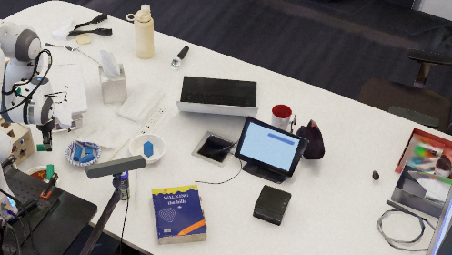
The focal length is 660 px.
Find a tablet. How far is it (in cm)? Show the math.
Position in the image: (266, 143)
Edges: (239, 140), (298, 164)
Span in pixels = √((298 − 239)² + (164 − 140)²) = 64 px
Actual span ≈ 26.1 cm
Distance from the camera = focal length × actual span / span in pixels = 660 × 26.1 / 64 = 269.2 cm
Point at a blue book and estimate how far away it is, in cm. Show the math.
Position in the image: (177, 213)
Edges: (155, 218), (203, 211)
Span in pixels = √((203 − 155)² + (218 − 211)²) = 49 px
Actual span ≈ 18.7 cm
Distance from the camera = focal length × actual span / span in pixels = 660 × 18.7 / 49 = 251.9 cm
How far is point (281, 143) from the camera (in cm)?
264.9
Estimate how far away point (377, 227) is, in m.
2.570
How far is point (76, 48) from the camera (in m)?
3.193
